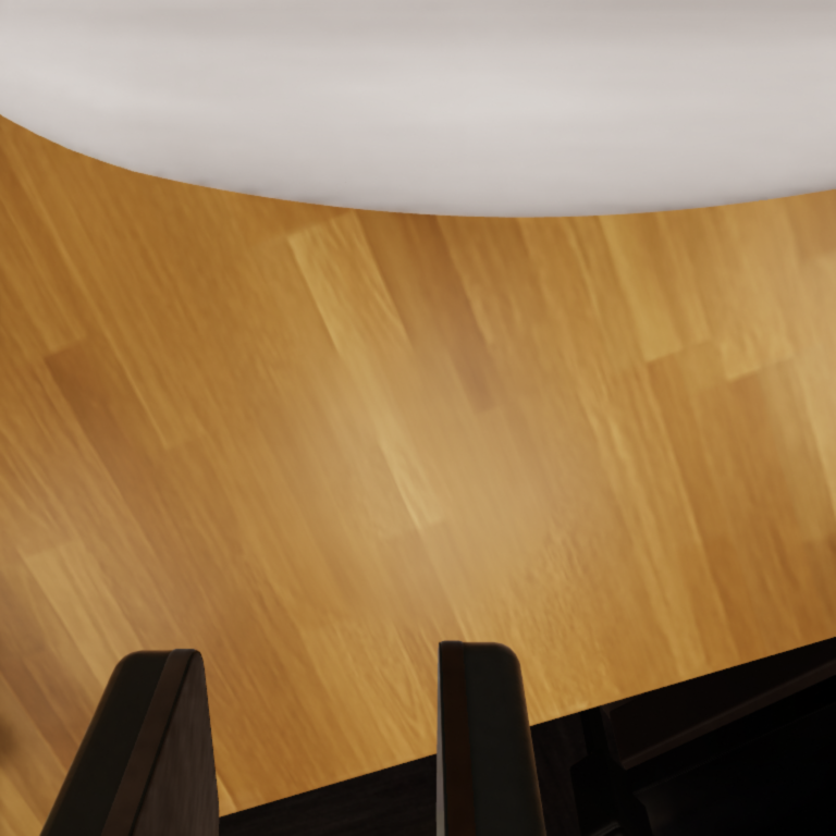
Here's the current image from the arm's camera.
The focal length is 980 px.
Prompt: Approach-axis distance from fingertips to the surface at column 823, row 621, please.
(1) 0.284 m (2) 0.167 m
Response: (1)

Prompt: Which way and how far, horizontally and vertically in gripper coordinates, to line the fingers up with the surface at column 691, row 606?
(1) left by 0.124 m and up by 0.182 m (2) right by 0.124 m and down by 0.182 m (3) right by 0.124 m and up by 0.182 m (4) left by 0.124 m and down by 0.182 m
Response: (2)

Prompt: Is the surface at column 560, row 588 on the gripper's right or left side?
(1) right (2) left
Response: (1)

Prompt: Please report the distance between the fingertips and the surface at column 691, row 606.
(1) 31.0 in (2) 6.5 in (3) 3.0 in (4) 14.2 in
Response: (4)

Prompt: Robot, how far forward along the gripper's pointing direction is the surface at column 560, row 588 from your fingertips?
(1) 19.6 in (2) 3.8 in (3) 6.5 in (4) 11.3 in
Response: (4)

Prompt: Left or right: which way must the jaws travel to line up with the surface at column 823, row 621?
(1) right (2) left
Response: (1)

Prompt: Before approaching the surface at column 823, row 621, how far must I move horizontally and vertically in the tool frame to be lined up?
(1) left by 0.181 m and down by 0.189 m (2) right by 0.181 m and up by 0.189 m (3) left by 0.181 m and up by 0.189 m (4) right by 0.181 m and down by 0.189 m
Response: (4)

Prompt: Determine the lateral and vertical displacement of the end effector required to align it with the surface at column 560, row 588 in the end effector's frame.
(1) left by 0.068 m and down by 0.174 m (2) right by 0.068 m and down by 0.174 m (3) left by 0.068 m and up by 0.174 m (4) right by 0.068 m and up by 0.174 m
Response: (2)

